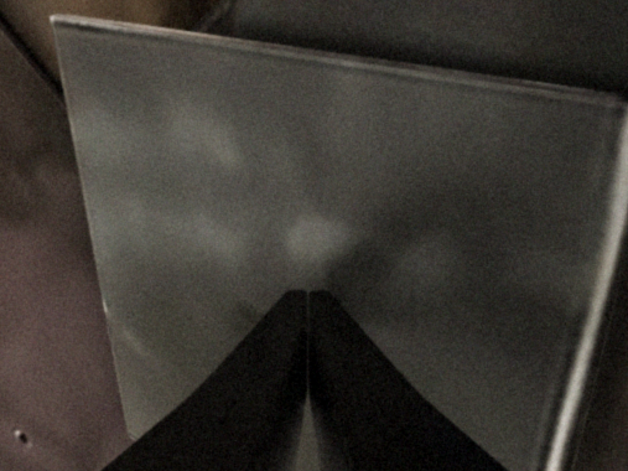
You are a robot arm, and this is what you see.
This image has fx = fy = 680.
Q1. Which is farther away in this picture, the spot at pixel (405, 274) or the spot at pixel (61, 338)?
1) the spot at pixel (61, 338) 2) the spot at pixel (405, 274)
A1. 1

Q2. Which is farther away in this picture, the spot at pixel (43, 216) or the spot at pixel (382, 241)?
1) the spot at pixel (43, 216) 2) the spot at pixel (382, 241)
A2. 1

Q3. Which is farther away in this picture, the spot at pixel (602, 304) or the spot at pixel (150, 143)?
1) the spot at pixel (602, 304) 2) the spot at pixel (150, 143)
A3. 2

